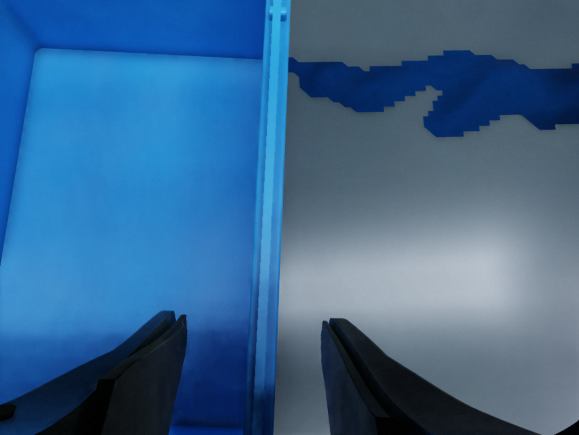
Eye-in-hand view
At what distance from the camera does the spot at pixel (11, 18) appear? 0.231 meters.
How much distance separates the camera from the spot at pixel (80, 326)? 0.227 meters.
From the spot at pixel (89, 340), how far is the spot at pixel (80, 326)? 0.008 meters.
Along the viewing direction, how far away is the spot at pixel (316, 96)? 0.259 meters.
